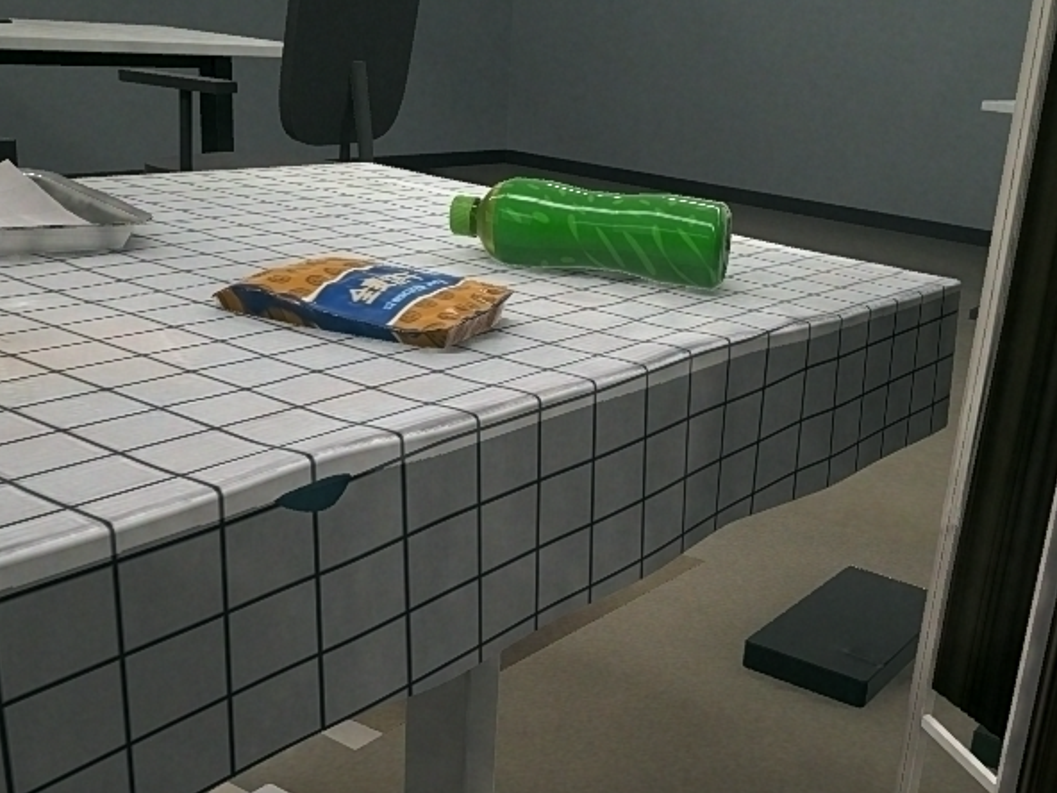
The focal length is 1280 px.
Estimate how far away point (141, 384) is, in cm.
61.1
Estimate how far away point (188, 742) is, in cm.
51.1
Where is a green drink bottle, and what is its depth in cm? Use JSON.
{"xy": [595, 220], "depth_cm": 93.4}
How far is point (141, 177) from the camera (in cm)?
119.4
